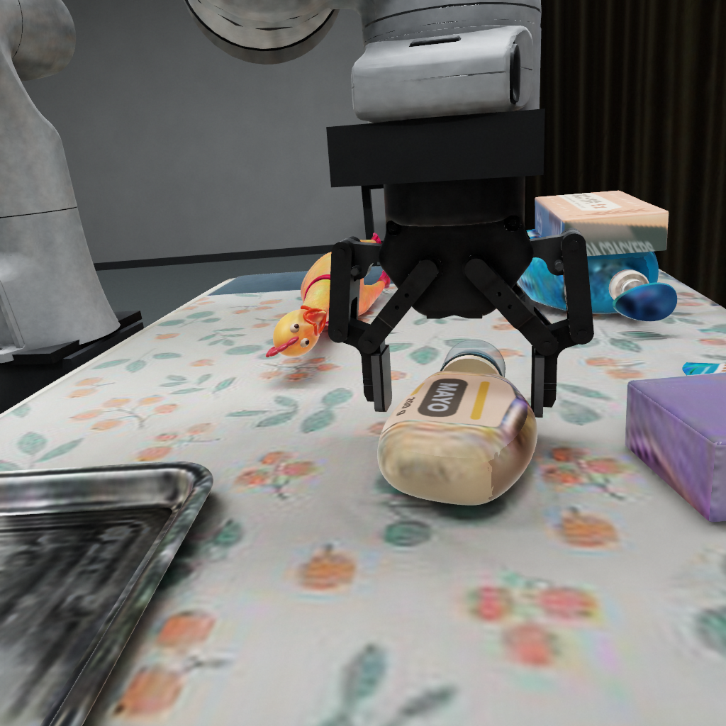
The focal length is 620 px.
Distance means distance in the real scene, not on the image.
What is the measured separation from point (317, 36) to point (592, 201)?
39.1cm

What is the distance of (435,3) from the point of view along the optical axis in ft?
0.892

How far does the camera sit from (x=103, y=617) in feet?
0.833

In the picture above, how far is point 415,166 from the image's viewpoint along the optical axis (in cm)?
26.3

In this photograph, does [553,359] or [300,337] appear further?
[300,337]

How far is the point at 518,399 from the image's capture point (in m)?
0.341

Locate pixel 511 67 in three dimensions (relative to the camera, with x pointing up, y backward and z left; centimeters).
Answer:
(11.7, -24.6, -5.9)

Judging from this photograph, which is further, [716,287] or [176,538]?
[716,287]

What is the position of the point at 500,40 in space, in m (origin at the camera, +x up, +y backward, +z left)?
(0.130, -0.251, -0.056)

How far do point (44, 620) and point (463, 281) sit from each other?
25.3 centimetres

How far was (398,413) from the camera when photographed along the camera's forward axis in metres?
0.335

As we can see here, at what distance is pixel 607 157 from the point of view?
1.017 metres

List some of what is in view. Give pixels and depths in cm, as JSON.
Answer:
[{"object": "rubber chicken", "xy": [296, 331], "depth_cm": 48.6}, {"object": "orange food box", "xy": [610, 228], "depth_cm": 56.3}, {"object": "sauce bottle", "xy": [444, 437], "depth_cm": 30.0}]

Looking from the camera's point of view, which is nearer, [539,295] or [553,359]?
[553,359]

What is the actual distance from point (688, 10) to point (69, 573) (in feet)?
3.302

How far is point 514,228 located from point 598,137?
81.3cm

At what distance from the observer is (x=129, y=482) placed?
13.49 inches

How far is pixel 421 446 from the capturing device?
300 millimetres
